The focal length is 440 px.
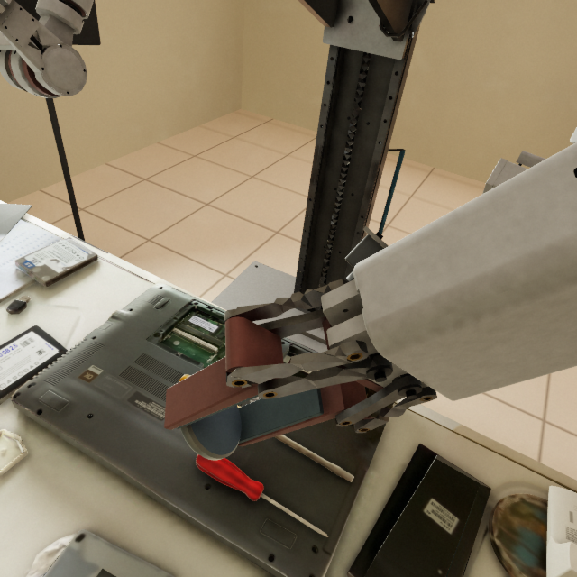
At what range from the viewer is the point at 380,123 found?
0.842m

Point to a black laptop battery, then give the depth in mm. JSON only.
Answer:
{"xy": [398, 542], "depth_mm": 417}

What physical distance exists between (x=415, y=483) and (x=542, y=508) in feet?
0.444

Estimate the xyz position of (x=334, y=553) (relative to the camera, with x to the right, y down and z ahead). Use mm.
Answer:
(42, 243, 406)

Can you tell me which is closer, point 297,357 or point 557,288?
point 557,288

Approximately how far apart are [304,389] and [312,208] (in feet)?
2.698

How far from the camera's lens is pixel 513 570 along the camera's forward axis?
1.377 feet

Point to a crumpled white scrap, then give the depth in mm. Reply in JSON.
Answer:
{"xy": [41, 559], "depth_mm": 390}

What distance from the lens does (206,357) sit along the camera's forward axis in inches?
22.71

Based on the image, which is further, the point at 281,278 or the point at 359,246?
the point at 281,278

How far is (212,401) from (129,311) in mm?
458

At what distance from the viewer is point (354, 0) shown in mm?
692

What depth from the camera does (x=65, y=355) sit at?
54.8cm

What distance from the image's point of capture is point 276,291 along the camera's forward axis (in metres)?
1.270

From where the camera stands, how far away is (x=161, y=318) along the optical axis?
609 mm

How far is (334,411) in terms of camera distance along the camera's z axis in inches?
8.68

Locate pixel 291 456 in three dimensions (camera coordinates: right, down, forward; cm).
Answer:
(0.3, 17.9, 47.0)

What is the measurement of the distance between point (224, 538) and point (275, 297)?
0.870 metres

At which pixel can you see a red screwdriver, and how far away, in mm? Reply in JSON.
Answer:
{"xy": [215, 467], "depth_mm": 428}

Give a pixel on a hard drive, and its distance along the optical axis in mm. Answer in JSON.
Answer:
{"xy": [53, 256], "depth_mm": 700}

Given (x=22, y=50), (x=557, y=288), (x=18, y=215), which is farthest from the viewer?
(x=18, y=215)
